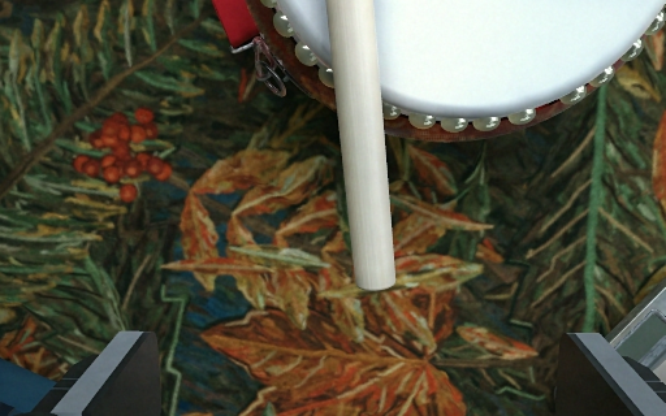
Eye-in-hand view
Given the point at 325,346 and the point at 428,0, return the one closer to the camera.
point at 428,0
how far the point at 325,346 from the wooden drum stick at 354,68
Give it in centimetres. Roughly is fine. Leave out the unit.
21
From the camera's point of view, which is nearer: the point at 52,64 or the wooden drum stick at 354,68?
wooden drum stick at 354,68
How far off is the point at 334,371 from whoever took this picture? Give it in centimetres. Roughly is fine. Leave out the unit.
39
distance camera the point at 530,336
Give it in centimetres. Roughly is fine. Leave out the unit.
39
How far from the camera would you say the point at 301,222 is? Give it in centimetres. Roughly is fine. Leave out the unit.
37
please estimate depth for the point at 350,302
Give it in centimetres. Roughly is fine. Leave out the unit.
38
